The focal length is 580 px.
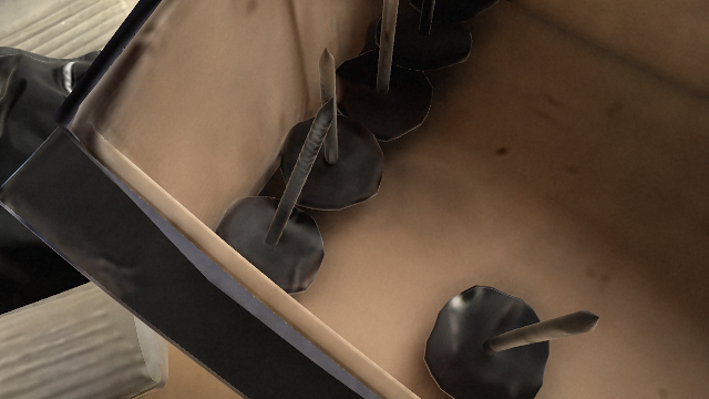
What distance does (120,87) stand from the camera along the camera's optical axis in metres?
0.09

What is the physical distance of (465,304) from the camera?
0.440 ft

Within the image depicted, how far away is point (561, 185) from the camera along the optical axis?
0.514 feet

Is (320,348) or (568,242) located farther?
(568,242)

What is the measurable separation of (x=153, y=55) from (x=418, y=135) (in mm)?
87

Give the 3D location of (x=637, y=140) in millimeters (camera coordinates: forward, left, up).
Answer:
(162, -79, 17)

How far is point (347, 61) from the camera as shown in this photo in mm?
160

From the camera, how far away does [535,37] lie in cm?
17.5

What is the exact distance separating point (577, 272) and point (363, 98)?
72 millimetres

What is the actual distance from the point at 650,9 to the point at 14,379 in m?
0.30

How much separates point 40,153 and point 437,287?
0.12 m

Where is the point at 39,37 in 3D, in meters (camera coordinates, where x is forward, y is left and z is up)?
(0.637, 0.346, 0.178)

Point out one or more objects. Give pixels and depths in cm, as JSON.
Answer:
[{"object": "broad-headed nail", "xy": [255, 232], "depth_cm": 13.9}]

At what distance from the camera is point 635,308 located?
14.4cm

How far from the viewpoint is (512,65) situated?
0.561 ft

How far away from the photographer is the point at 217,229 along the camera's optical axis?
0.446ft

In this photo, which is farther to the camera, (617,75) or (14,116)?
(14,116)

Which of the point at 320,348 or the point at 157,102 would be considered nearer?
the point at 320,348
